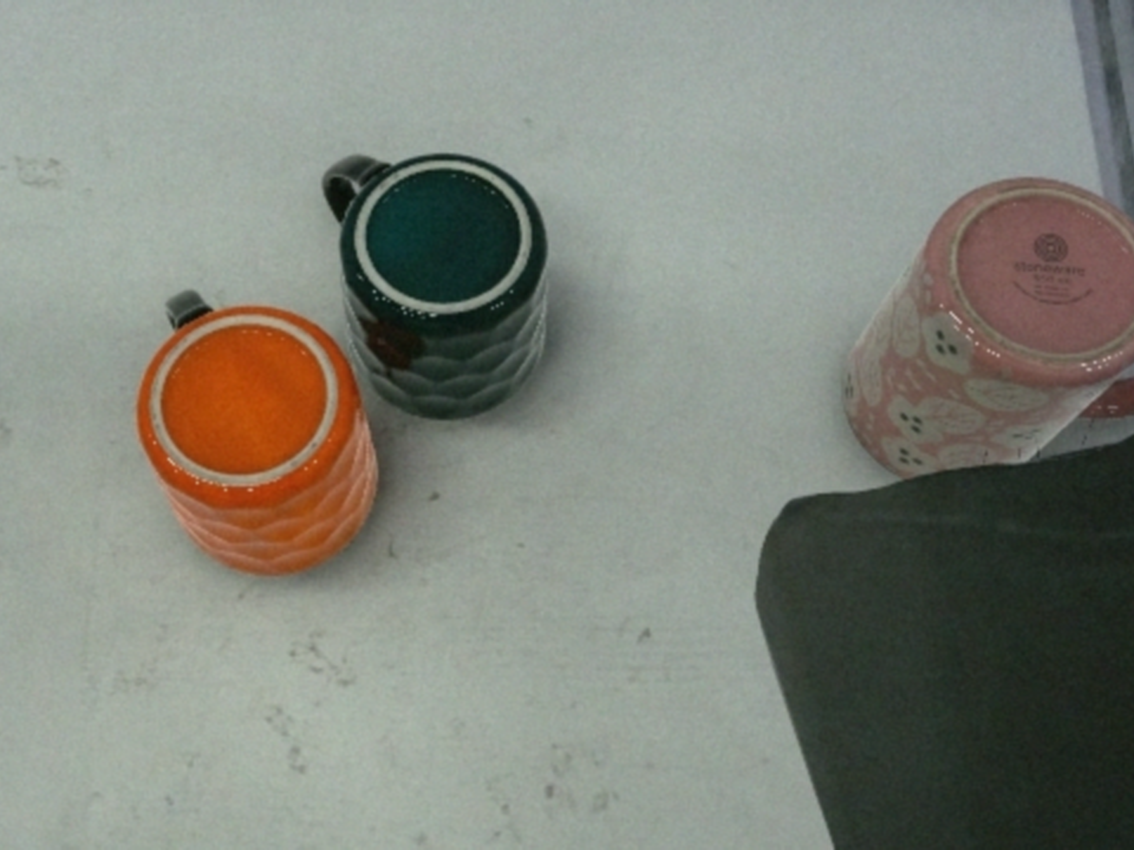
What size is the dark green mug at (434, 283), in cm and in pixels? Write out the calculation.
Physical span ≈ 11.5 cm
Endpoints: (434, 154), (434, 419)
Apparent span = 419 - 154 = 265 px
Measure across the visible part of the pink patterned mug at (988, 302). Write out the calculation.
Physical span ≈ 10.3 cm
Endpoints: (949, 205), (1044, 443)
Apparent span = √((1044 - 949)² + (443 - 205)²) = 256 px
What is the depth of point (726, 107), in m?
0.64
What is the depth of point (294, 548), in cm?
52.1
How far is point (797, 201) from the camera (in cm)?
61.9
